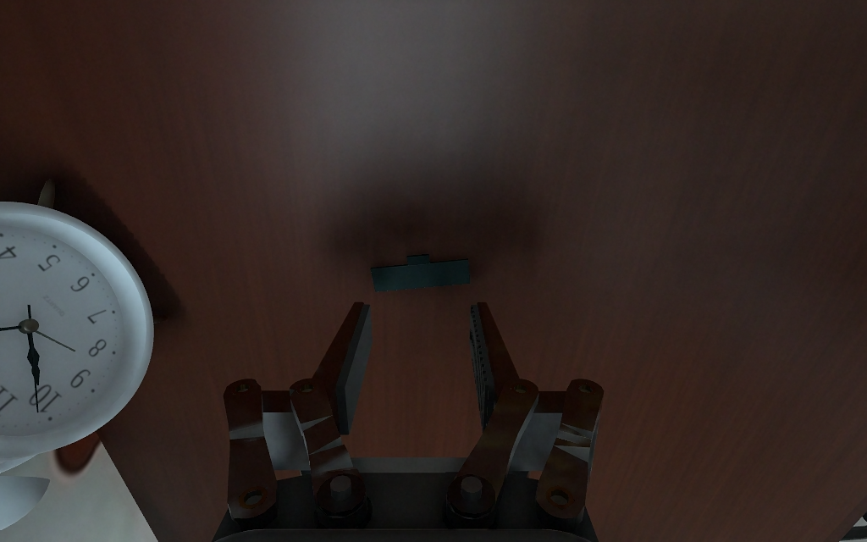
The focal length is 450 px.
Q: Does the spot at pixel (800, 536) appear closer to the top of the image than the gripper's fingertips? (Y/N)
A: N
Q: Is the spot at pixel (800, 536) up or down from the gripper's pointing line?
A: down
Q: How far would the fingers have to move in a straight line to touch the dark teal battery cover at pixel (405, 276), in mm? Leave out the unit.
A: 44
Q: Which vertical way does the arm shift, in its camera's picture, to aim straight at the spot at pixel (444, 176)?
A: up
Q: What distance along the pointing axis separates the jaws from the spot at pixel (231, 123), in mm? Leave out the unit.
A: 30
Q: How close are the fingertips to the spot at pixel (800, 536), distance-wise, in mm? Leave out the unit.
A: 425
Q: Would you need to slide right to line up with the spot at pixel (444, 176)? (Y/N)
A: Y
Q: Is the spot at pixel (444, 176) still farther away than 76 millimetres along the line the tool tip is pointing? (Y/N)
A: N
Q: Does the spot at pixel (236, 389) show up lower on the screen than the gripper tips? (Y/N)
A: Y
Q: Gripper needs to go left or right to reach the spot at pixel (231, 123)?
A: left
